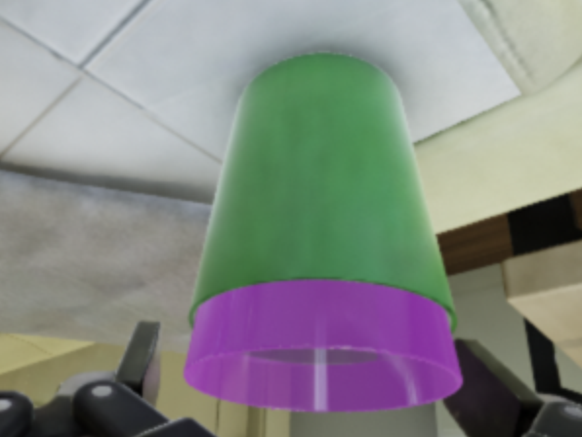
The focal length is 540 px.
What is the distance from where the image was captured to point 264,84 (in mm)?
173

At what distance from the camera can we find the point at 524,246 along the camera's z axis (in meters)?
0.435

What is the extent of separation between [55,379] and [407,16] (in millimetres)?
1182

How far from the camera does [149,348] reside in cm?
12.7

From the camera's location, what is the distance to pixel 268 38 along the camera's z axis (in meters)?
0.171

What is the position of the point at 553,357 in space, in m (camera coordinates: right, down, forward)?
(0.181, 0.100, 0.384)

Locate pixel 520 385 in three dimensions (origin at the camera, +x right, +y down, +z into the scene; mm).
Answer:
(54, 41, 131)

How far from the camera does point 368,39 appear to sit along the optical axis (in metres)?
0.173

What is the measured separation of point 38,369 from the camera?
1.096m

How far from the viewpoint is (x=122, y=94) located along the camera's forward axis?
192 millimetres

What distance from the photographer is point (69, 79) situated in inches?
7.28
